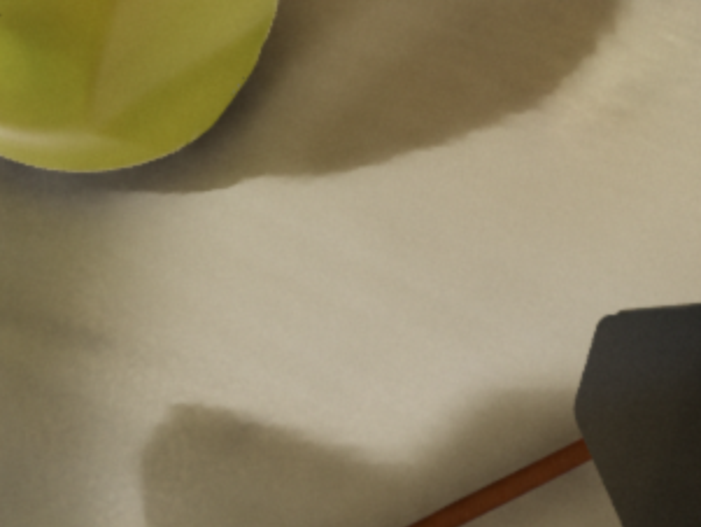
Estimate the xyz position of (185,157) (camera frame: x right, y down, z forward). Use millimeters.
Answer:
(-29, -19, 159)

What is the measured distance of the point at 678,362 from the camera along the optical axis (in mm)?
69

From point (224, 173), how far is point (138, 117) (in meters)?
0.026

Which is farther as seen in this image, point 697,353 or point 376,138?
point 376,138

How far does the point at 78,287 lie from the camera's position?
0.147 m

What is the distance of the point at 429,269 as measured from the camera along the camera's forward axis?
157 mm

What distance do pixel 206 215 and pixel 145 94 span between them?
2.7 cm

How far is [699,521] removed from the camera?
0.068 m

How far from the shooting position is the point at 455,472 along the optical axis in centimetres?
14.4

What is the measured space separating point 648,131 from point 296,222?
0.216 feet

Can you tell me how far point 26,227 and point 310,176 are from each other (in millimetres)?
50

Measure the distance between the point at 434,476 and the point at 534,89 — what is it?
7.3 centimetres

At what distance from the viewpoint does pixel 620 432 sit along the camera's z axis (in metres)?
0.079

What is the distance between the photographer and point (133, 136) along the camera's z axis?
0.449 feet

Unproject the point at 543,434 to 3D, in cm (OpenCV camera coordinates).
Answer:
(2.8, 2.6, 14.8)

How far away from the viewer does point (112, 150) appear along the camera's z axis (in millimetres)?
138

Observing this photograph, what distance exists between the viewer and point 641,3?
185 millimetres

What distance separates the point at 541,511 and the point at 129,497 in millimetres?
60

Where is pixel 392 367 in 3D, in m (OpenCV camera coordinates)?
(0.006, 0.016, 0.149)
